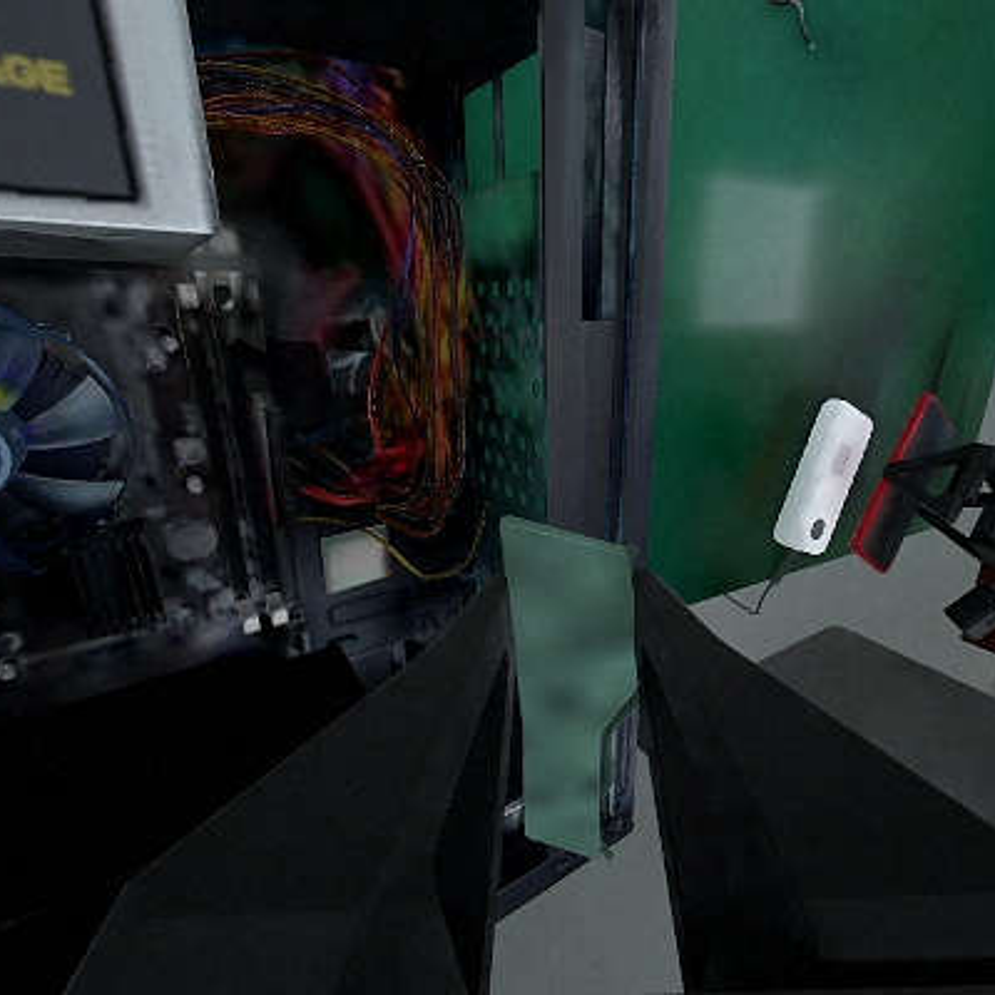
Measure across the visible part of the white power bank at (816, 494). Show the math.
Real span: about 14.8 cm
Edge pixels: (796, 549), (851, 405)
Apparent span = sqrt((851 - 796)^2 + (549 - 405)^2) = 154 px
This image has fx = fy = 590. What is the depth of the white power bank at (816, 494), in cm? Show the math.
Depth = focal length * real span / apparent span = 590 * 14.8 / 154 = 56.7 cm
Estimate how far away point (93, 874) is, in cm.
18.6
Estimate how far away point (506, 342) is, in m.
0.296
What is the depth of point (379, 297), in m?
0.299
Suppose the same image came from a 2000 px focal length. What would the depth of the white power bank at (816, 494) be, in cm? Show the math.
Depth = focal length * real span / apparent span = 2000 * 14.8 / 154 = 192.2 cm
